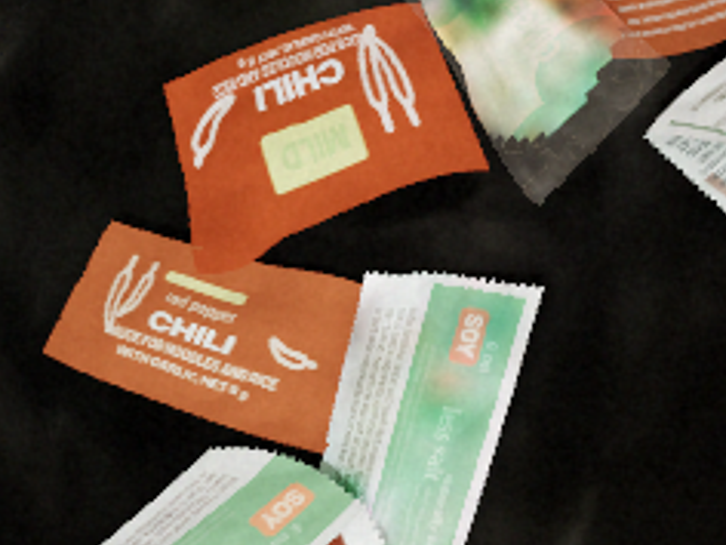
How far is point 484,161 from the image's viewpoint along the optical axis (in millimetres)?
360

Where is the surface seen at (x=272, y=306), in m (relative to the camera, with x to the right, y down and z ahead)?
(-0.022, 0.008, 0.366)

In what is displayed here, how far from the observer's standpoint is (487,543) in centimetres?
34.1

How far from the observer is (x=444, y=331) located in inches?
13.85

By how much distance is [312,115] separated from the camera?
374 mm

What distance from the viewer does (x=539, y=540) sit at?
337mm

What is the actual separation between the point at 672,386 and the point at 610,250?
3.5 cm

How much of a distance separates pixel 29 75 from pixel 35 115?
0.012 m

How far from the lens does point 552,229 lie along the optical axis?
0.353 meters

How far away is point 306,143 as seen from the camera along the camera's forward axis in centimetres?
37.3

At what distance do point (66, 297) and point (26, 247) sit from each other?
1.9 cm

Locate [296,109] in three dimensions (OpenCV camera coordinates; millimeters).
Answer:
(-17, -41, 376)

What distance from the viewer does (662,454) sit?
1.094 feet

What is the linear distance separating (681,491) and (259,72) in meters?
0.149

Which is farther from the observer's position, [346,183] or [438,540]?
[346,183]

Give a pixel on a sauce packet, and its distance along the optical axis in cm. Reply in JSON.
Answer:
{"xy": [456, 364], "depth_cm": 34.9}

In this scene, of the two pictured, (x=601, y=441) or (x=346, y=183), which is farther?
(x=346, y=183)
